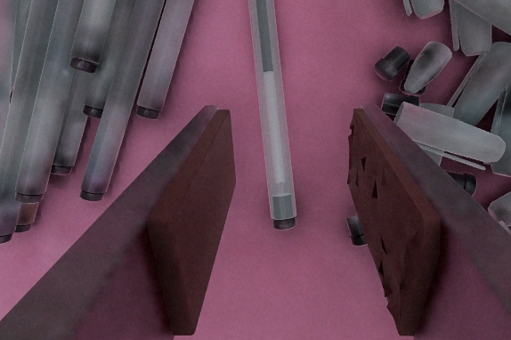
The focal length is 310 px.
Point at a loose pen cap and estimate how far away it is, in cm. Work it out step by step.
Position in the image: (454, 131)
Opposite edges: (444, 151), (454, 119)
Size in the image = sqrt((454 - 444)^2 + (151 - 119)^2) = 34 px
Real size: about 1.0 cm
Distance from the camera = focal length * real size / size in the image = 310 * 1.0 / 34 = 9.1 cm
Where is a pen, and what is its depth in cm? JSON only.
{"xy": [178, 23], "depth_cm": 11.8}
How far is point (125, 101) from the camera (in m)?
0.122
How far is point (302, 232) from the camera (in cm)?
11.9
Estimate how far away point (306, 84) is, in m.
0.119
